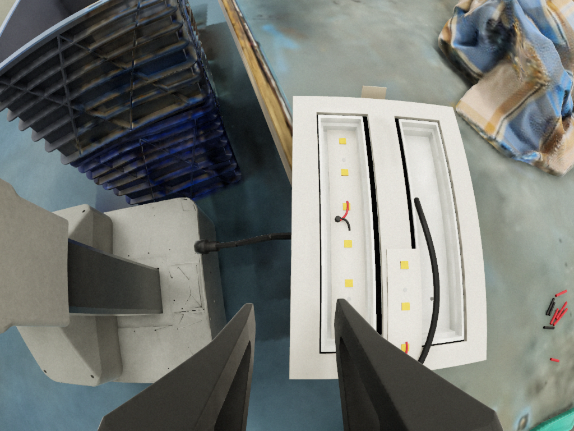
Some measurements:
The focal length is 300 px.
- real distance the spot at (343, 85) to the spot at (181, 212): 66.2 cm
- dist the white led strip @ (401, 305) to the spot at (419, 331): 1.6 cm
- the white led strip @ (401, 305) depth: 13.0 cm
- true distance the spot at (533, 253) to the spot at (221, 324): 79.2 cm
- the spot at (181, 212) depth (from camera): 78.1 cm
- deeper object, the spot at (533, 253) vs the spot at (221, 324): The spot at (221, 324)
- the spot at (343, 85) depth from viewpoint: 21.6 cm
- the spot at (419, 331) observed depth: 12.6 cm
